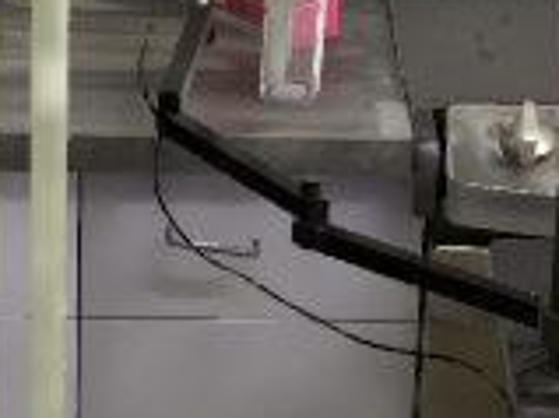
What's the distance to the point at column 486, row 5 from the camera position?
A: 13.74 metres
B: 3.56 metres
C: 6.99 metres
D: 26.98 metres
B

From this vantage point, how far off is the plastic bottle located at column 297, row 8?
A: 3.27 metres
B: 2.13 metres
A

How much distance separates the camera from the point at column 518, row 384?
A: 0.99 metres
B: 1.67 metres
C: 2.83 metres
C

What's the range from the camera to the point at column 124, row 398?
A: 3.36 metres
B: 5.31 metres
A

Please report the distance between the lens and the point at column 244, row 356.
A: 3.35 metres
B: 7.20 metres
A

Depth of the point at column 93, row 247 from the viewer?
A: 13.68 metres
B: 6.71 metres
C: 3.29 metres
C

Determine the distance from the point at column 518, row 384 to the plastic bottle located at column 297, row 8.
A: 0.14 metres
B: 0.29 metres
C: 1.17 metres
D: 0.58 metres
D

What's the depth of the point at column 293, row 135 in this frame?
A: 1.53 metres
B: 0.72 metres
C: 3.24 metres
C

